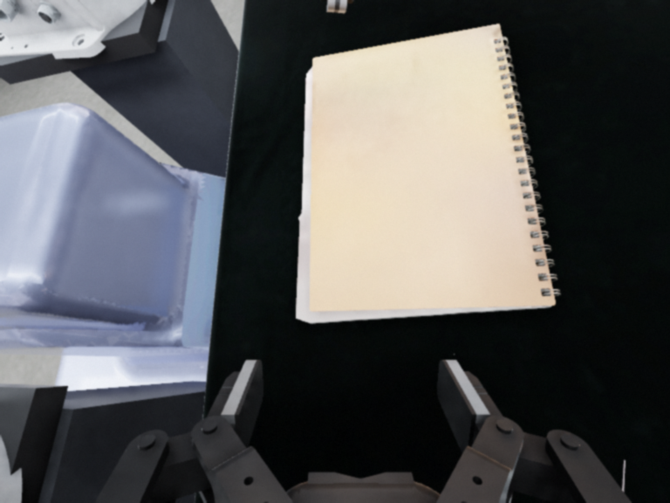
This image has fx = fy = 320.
how much behind pixel (360, 335) is pixel (213, 40)
Answer: About 24.0 cm.
Between the brown spiral notebook at (406, 132) and pixel (547, 232), what's the distance?
Answer: About 11.2 cm.
Tell me how far into the scene the brown spiral notebook at (406, 132) sits, measured from the camera.
Answer: About 23.0 cm.
